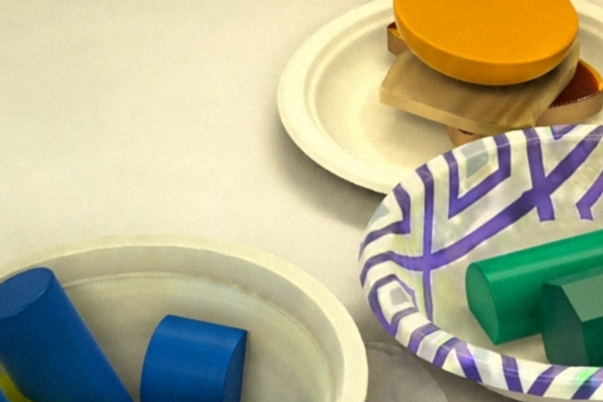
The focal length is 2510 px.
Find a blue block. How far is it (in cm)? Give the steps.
Pixel: (60, 372)
Opposite edges: (10, 382), (90, 332)
Span in the image = √((90 - 10)² + (382 - 332)²) = 94 px
Real span ≈ 3.0 cm
Depth = focal length · real span / span in the image = 2510 · 3.0 / 94 = 80.1 cm
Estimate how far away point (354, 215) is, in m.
0.935
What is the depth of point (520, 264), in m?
0.860
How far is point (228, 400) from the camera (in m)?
0.817
